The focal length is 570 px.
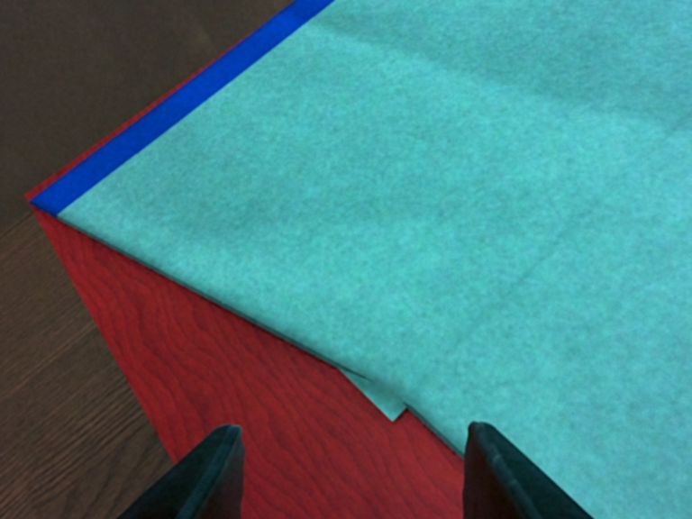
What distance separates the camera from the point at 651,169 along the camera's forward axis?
8.10 inches

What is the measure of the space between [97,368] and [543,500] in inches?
13.22

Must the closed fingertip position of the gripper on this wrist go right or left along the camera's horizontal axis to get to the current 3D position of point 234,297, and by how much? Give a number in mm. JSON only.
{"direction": "left", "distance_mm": 46}

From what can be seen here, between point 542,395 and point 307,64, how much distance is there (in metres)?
0.21

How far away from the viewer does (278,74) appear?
309 millimetres

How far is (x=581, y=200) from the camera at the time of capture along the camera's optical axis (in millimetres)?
207

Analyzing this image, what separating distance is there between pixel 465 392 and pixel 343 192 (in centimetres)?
10.4

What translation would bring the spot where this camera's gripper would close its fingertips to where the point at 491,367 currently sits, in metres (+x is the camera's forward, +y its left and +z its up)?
(0.086, -0.045, -0.001)

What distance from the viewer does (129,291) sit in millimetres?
253

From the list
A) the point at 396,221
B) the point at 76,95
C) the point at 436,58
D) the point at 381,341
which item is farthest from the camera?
the point at 76,95

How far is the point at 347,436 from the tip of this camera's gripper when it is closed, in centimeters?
9.5

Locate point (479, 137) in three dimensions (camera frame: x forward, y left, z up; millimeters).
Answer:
(239, -56, 52)

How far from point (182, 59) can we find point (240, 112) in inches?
8.40

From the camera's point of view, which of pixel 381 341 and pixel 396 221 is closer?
pixel 381 341

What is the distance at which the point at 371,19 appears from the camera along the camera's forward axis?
0.31 metres

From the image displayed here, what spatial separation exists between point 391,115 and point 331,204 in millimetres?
55

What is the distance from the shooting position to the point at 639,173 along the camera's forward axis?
206 mm

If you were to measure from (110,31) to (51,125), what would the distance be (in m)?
0.09

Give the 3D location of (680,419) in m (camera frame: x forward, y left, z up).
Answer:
(0.157, -0.093, -0.044)

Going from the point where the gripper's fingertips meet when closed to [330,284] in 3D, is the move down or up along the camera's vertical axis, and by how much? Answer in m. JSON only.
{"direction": "up", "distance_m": 0.023}

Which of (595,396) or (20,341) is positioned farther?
(20,341)

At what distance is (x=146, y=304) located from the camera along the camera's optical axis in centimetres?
24.6

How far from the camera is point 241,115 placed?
0.974 ft

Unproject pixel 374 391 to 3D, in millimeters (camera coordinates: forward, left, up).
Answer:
(189, -9, -44)

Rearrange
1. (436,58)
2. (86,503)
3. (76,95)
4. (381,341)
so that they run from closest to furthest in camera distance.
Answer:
(381,341)
(436,58)
(86,503)
(76,95)

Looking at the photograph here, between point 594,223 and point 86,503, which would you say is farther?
point 86,503

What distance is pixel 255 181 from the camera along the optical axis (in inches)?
10.39
